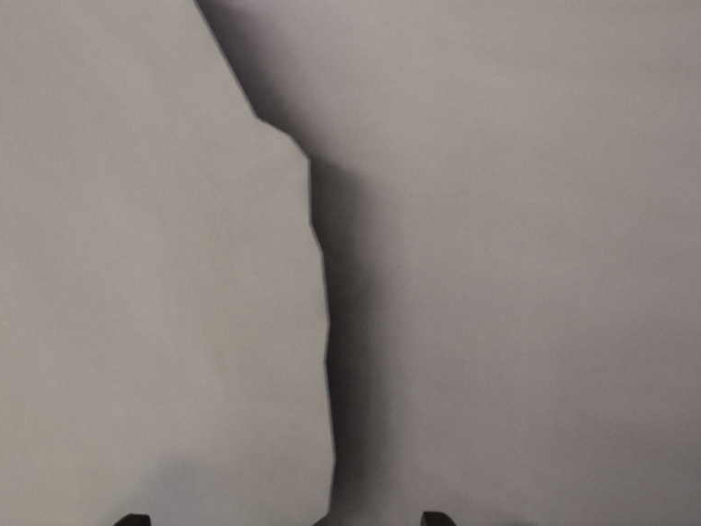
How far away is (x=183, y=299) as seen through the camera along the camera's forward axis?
13.1 centimetres

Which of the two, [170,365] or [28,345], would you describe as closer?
[170,365]

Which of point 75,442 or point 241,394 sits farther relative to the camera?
point 75,442

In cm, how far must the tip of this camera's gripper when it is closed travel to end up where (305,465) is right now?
2.1

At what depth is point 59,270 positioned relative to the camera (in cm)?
14.9

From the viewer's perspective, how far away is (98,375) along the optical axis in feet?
0.492

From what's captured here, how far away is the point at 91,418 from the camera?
0.508 feet

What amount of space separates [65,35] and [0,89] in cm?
2.2

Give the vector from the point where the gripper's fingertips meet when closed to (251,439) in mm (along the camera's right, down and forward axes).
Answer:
(-7, -10, 22)

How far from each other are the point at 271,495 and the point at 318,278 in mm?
39

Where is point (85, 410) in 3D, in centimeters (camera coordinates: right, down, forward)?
(-4.9, 2.7, 15.5)

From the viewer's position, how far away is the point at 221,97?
0.394ft

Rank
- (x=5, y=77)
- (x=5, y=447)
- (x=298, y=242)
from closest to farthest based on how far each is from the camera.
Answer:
(x=298, y=242)
(x=5, y=77)
(x=5, y=447)

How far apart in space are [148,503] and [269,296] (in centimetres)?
5.4

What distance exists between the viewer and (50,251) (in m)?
0.149

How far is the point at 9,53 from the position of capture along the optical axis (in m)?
0.142

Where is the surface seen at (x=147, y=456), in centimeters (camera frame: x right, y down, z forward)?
(-3.6, 3.4, 14.7)

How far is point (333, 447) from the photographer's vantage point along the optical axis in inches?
4.96

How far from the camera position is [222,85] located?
120mm

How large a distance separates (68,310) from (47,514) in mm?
52

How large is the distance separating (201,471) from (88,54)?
7.0cm

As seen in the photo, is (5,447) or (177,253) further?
(5,447)

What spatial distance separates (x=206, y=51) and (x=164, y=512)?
8.1cm

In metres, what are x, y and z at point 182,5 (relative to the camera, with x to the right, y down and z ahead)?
(-0.024, -0.037, 0.121)

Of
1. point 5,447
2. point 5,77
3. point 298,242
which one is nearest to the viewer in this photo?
point 298,242
